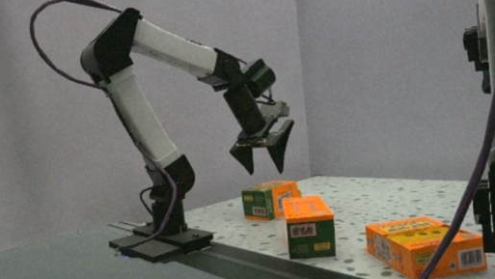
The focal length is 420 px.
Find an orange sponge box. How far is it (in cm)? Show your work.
Pixel: (305, 219)
Endpoints: (284, 229), (334, 225)
Size in pixels = √((334 − 284)² + (229 − 225)²) = 50 px
Physical size ≈ 7.6 cm
Depth = focal length × physical size / size in pixels = 420 × 7.6 / 50 = 63.8 cm
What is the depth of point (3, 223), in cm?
91.4
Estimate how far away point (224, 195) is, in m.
1.299
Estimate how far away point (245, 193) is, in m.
0.954
